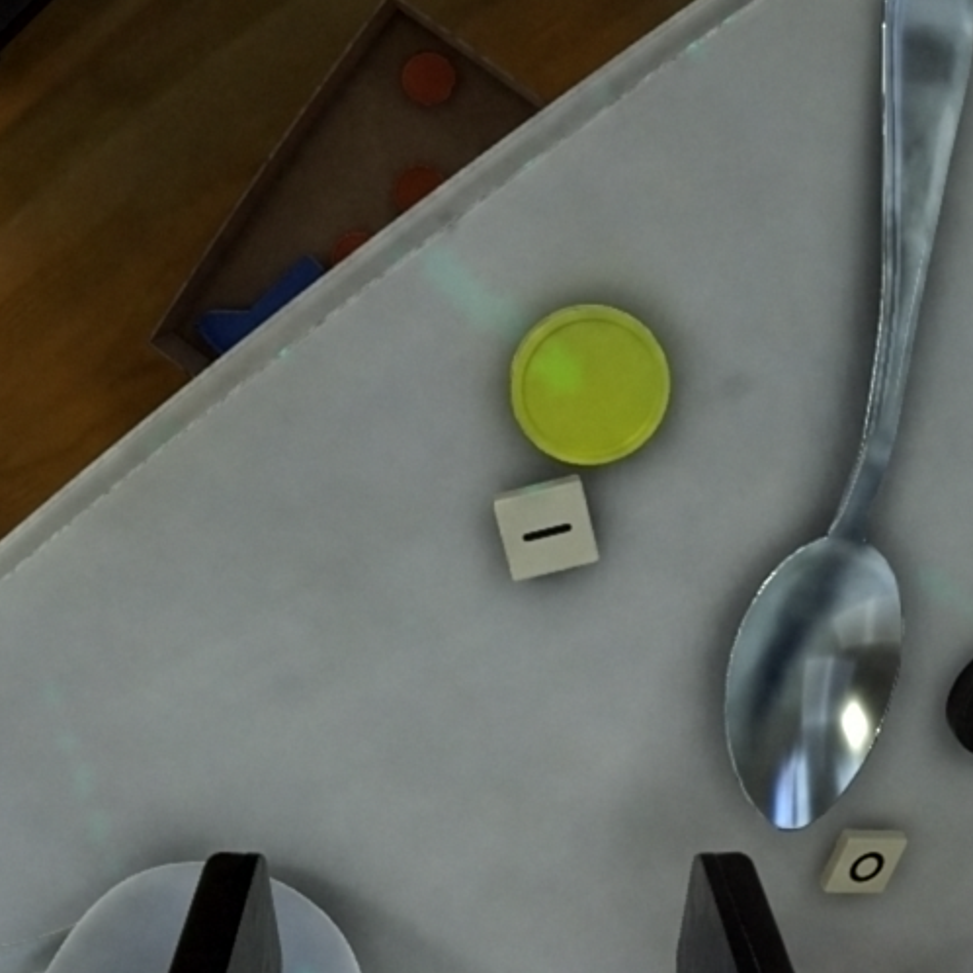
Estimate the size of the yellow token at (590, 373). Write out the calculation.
Physical size ≈ 3.3 cm
Opposite edges: (590, 305), (590, 465)
Size in pixels = 465 − 305 = 160 px
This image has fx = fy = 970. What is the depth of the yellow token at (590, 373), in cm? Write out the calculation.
Distance from the camera = focal length × physical size / size in pixels = 970 × 3.3 / 160 = 20.0 cm
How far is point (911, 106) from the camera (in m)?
0.186
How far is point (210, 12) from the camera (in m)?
0.773
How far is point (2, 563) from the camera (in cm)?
21.4
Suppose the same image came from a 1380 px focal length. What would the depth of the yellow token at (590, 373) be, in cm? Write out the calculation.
Distance from the camera = focal length × physical size / size in pixels = 1380 × 3.3 / 160 = 28.5 cm
